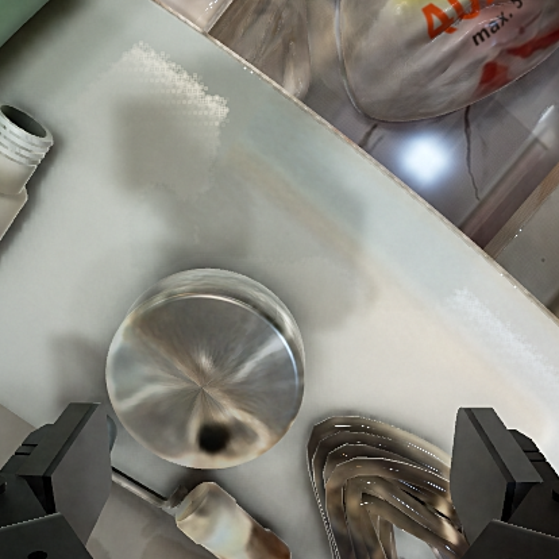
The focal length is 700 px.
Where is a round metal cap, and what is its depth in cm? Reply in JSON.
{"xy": [215, 378], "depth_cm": 19.0}
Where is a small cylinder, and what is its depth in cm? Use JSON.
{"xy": [258, 544], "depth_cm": 21.9}
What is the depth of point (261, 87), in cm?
17.6
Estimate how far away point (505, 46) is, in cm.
83.7
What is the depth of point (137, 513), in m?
0.221
